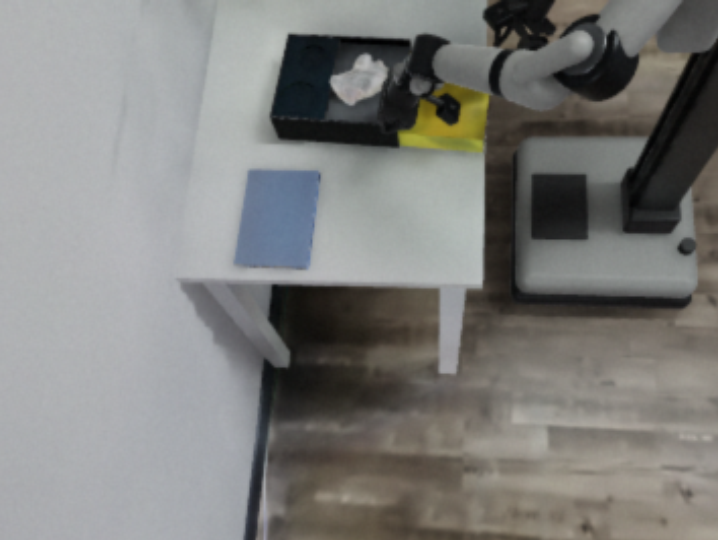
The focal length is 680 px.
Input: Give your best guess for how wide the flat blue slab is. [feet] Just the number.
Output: 0.5
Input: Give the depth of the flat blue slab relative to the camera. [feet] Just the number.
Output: 4.4
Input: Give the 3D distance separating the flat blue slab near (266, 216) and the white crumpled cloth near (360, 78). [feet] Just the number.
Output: 1.1
